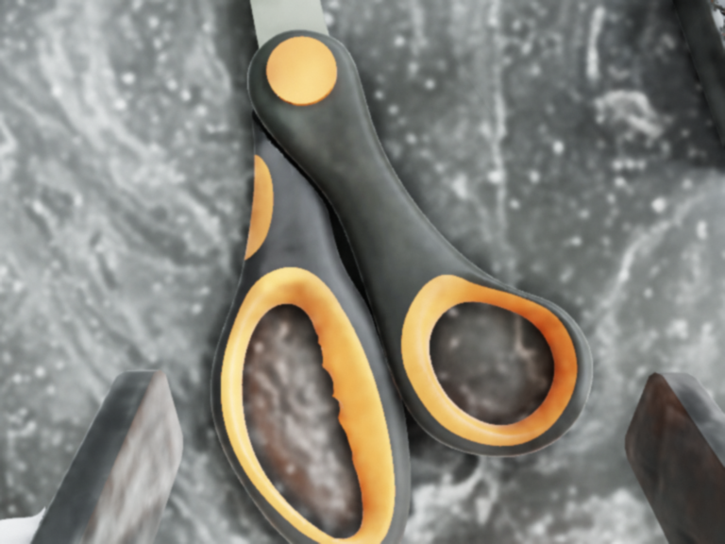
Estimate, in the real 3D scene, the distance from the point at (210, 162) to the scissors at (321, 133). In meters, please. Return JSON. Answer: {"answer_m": 0.03}
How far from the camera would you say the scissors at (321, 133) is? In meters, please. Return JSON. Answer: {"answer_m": 0.11}
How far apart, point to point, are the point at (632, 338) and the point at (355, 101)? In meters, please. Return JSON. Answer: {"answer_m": 0.08}
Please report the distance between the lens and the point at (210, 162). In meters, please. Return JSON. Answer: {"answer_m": 0.12}
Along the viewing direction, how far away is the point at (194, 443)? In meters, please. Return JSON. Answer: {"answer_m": 0.12}
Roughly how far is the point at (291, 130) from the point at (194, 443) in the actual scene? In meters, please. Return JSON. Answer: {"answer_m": 0.07}
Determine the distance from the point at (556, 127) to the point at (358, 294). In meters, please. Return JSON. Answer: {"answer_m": 0.06}
